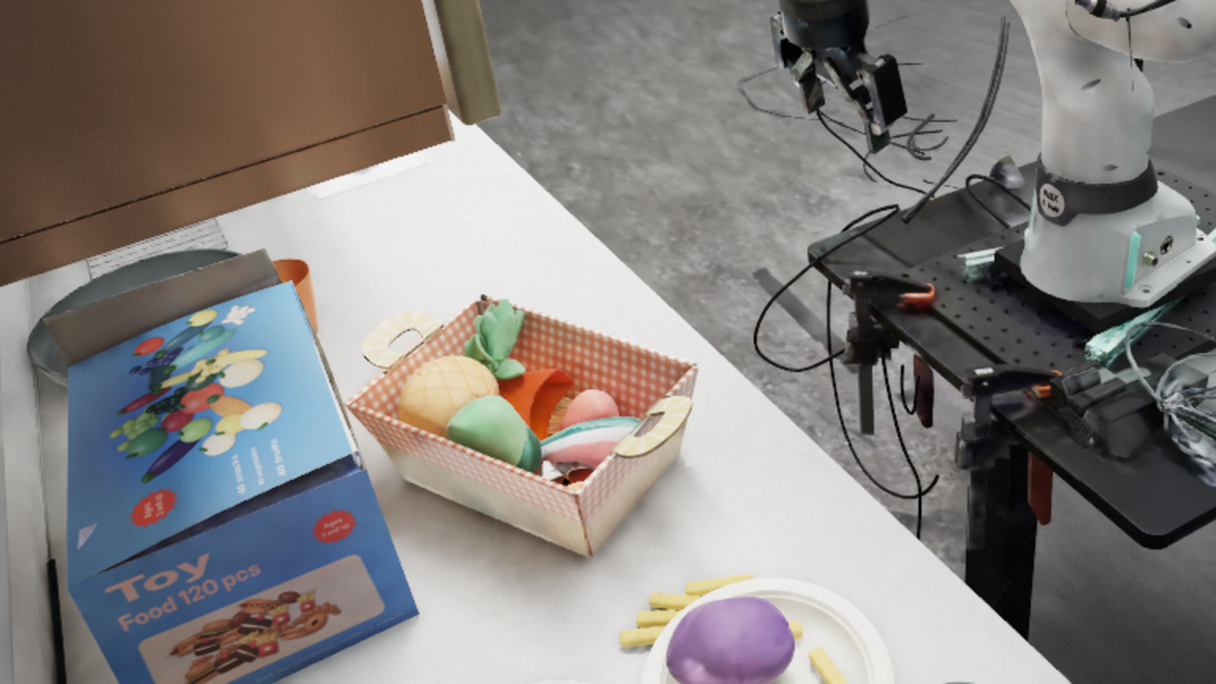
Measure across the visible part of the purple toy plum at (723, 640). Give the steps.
True size ≈ 8.9 cm
Endpoints: (670, 640), (794, 640)
Size in the image = 794 - 670 = 124 px
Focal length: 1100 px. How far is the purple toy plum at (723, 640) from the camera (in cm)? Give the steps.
Depth = focal length · true size / size in the image = 1100 · 8.9 / 124 = 79.0 cm
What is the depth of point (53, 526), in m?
1.015
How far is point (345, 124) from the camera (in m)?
0.442
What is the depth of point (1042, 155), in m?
1.187
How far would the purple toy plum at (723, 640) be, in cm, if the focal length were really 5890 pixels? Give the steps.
Depth = focal length · true size / size in the image = 5890 · 8.9 / 124 = 422.8 cm
